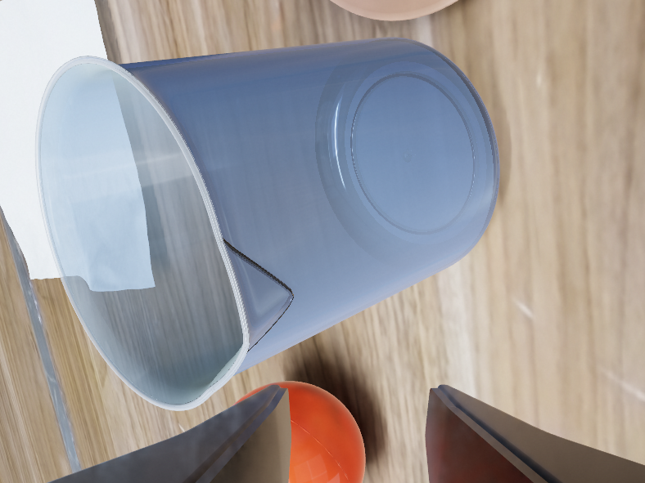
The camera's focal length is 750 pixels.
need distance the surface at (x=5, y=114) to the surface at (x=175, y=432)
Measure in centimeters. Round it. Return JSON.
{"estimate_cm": 20}

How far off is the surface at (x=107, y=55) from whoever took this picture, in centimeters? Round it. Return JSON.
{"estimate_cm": 34}

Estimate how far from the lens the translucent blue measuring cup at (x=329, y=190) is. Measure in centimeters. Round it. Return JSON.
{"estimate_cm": 15}

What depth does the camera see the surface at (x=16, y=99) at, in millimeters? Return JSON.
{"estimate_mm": 412}

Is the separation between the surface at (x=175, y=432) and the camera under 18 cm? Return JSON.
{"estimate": false}

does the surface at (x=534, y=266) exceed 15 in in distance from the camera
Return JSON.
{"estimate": false}

